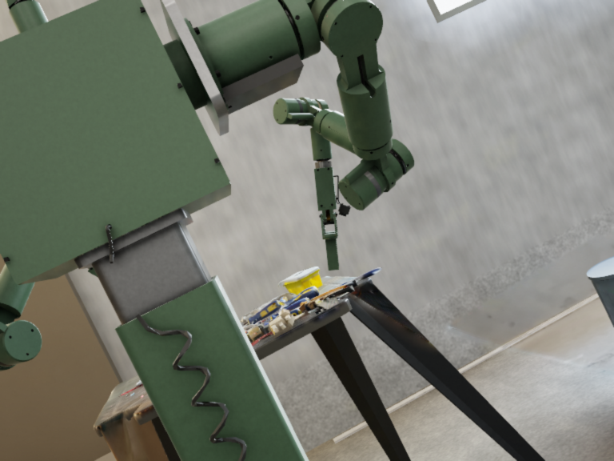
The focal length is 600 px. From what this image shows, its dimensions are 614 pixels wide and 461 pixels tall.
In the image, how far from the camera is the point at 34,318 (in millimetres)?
2297

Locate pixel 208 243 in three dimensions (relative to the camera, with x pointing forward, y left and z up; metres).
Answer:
(2.441, 0.402, -0.054)

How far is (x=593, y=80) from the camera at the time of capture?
2.673 m

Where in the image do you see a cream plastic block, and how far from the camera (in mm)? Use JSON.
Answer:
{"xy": [285, 314], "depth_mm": 1226}

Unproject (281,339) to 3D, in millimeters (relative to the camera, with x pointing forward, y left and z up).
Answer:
(1194, 50, -218)

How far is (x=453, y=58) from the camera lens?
8.512ft

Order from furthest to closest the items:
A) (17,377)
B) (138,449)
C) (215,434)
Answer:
(17,377) > (138,449) > (215,434)

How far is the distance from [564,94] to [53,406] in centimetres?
249.6

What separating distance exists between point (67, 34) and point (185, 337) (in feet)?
1.370

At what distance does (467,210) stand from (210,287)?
197.2 cm

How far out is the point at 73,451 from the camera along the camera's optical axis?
2.300m

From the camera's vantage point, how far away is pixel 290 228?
8.151 ft

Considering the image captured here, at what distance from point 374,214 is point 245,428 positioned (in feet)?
5.923

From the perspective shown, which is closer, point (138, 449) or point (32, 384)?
point (138, 449)

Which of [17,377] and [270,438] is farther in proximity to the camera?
[17,377]

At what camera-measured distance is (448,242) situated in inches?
101.10

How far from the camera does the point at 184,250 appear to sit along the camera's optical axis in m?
0.801

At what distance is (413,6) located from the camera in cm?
257.9
